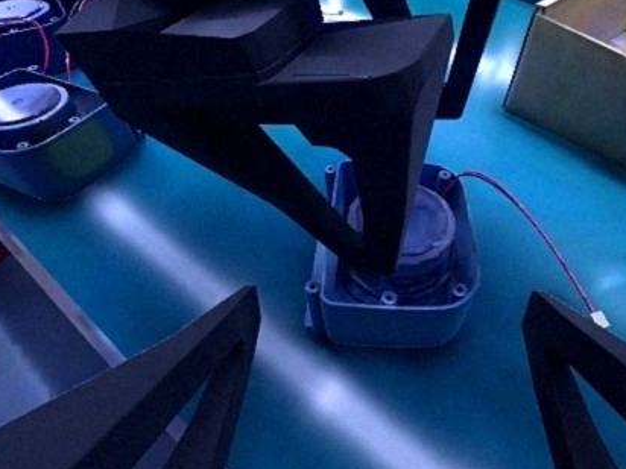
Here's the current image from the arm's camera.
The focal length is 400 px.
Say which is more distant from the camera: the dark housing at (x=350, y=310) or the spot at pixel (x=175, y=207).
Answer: The spot at pixel (x=175, y=207) sits farther back.
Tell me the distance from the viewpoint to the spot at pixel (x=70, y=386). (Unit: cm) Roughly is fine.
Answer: About 98 cm from the camera.
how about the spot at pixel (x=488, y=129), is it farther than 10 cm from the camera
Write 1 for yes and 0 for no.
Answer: 1
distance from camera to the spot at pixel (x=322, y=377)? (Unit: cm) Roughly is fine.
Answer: Depth: 16 cm.
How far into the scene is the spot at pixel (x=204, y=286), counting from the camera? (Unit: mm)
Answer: It's 195 mm away.
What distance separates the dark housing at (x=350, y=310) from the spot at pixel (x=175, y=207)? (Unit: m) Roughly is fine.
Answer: About 0.13 m apart.
